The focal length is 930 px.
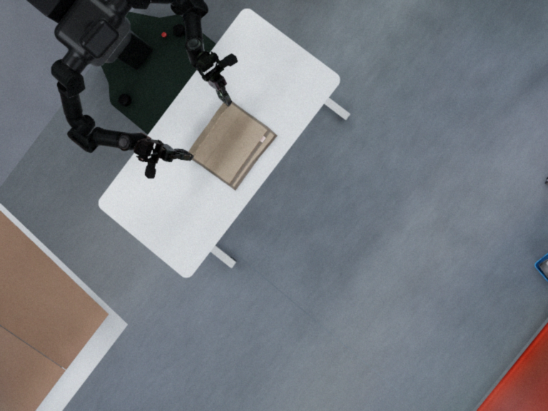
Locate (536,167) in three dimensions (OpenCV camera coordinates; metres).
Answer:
(1.390, -0.202, 4.949)

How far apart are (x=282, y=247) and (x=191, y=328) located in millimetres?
682

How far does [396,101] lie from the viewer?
200.52 inches

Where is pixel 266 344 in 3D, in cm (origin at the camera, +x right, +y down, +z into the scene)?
(-4.1, 76.4, 514.4)

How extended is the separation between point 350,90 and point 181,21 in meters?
0.994

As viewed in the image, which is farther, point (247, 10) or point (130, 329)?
point (130, 329)

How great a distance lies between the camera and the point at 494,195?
195.98 inches

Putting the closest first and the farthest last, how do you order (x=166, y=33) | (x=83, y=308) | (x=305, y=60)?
(x=305, y=60)
(x=166, y=33)
(x=83, y=308)

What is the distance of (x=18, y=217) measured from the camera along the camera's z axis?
17.816 ft

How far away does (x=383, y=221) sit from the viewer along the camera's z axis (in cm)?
507.1

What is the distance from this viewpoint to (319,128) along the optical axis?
16.922 feet

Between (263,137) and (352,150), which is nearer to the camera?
(263,137)

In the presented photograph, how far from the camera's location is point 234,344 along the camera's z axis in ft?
16.975

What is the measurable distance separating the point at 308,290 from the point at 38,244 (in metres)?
1.597

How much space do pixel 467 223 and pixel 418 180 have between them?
0.348 metres

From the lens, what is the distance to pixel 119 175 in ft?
14.828

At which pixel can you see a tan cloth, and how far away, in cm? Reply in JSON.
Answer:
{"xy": [228, 144], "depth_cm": 442.0}

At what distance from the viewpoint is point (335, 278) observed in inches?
200.72
